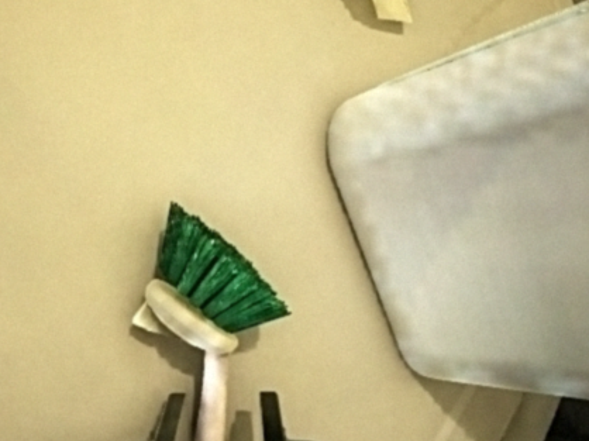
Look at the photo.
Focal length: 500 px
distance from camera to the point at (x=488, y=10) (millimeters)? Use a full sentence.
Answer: Seen from the camera, the point at (x=488, y=10) lies at a depth of 414 millimeters.
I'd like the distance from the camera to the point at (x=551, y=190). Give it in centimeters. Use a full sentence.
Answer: The point at (x=551, y=190) lies at roughly 19.7 centimeters from the camera.
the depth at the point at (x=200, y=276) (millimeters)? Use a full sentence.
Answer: From the lens, the point at (x=200, y=276) is about 163 millimeters away.
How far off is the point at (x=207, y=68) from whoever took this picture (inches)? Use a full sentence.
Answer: The range from the camera to the point at (x=207, y=68) is 8.5 inches.
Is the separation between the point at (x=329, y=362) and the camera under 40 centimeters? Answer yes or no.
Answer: yes
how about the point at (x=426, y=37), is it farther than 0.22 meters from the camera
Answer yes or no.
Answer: yes
